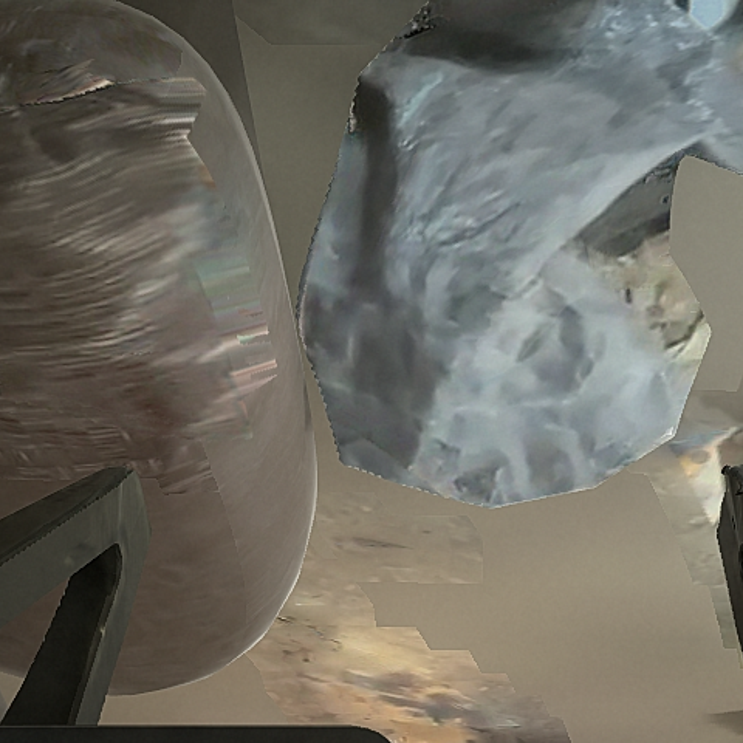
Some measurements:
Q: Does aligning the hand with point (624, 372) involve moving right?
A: Yes
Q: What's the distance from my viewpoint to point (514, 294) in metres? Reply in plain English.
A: The z-distance from the camera to point (514, 294) is 0.541 meters.
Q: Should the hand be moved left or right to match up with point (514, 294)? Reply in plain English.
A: From the hand's current position, point (514, 294) is to the right.
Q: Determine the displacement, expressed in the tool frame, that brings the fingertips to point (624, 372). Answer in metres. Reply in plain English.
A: The fingertips will meet point (624, 372) after a gripper-frame move of 0.099 meters to the right, 0.192 meters down and 0.378 meters forward.
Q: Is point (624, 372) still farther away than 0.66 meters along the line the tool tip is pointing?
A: No
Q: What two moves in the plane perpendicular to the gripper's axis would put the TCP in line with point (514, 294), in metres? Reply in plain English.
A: To line the gripper up with point (514, 294) in its own frame, it should move 0.032 meters to the right and 0.136 meters down.
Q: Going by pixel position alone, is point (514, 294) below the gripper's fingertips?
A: No.
